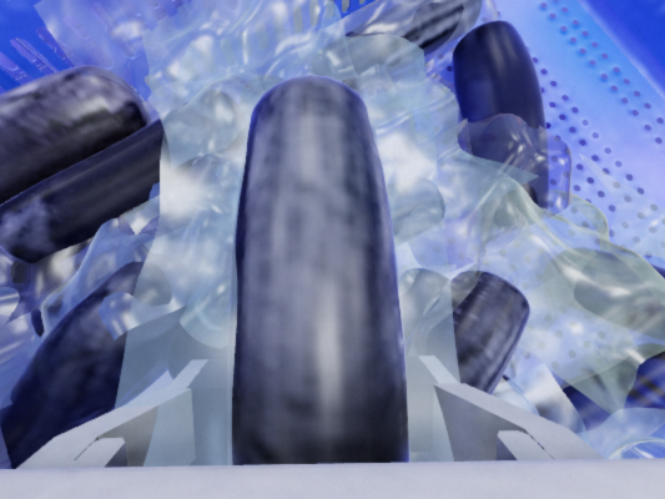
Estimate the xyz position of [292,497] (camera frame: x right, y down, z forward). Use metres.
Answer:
(-0.005, 0.027, 0.030)

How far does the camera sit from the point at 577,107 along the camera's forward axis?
0.802ft

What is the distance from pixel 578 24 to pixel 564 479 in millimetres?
367

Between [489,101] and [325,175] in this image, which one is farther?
[489,101]

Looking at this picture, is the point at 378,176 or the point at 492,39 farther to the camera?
the point at 492,39

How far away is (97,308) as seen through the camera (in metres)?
0.112

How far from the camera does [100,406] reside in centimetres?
11.7

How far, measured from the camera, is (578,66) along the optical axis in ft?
0.827

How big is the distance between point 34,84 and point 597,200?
14.38 inches

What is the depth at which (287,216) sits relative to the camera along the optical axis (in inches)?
2.46

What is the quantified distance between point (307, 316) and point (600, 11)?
1.248ft

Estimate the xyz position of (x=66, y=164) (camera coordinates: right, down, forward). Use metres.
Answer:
(-0.140, -0.045, 0.140)

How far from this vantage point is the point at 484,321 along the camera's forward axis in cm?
14.5

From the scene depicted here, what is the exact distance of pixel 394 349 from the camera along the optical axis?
0.063 metres

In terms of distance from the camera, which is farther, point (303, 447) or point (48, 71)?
point (48, 71)

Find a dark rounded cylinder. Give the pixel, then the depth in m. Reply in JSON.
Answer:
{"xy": [260, 258], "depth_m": 0.062}

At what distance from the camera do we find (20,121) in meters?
0.125

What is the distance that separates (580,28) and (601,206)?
0.532 feet
